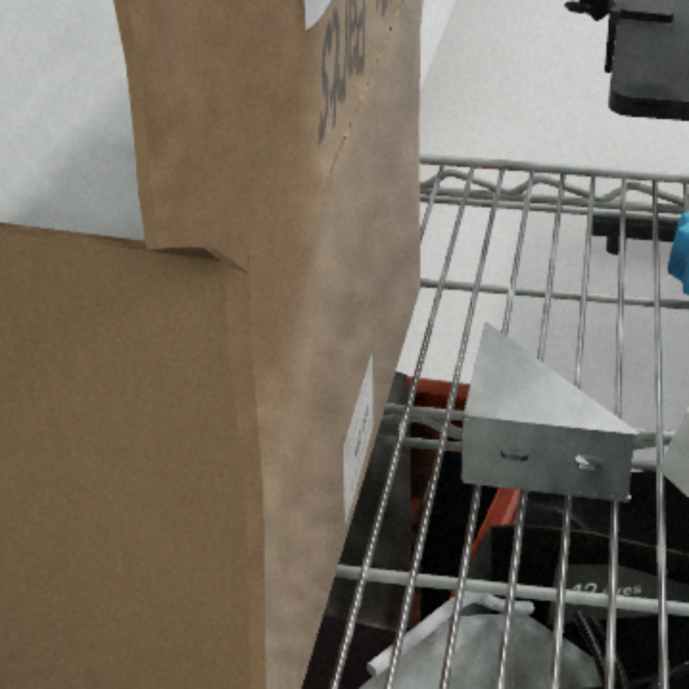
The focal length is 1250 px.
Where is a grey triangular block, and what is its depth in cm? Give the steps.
Location: (501, 438)
Endpoints: (466, 402), (623, 420)
Span in pixels = √((623 − 466)² + (420 − 402)²) = 158 px
Actual span ≈ 6.8 cm
Depth = focal length × actual span / span in pixels = 1250 × 6.8 / 158 = 53.8 cm
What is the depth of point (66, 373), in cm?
34.8
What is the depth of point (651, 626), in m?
0.664
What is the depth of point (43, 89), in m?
0.469
